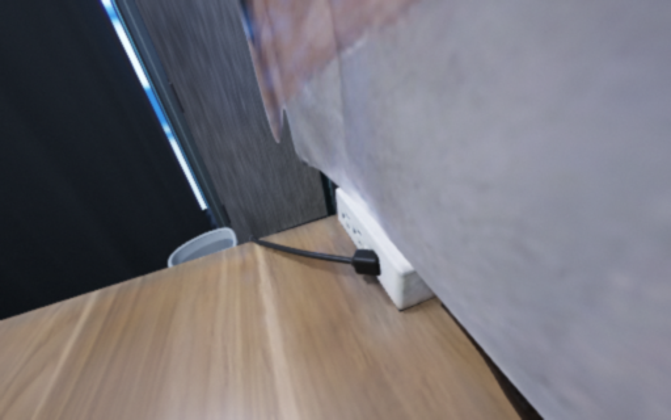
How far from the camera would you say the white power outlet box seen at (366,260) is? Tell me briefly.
Around 0.229 meters.

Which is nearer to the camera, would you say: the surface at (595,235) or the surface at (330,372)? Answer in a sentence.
The surface at (595,235) is closer.

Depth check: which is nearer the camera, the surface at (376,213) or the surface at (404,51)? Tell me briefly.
The surface at (404,51), I think.

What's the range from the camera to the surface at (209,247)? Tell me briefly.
Estimated at 1.325 meters.

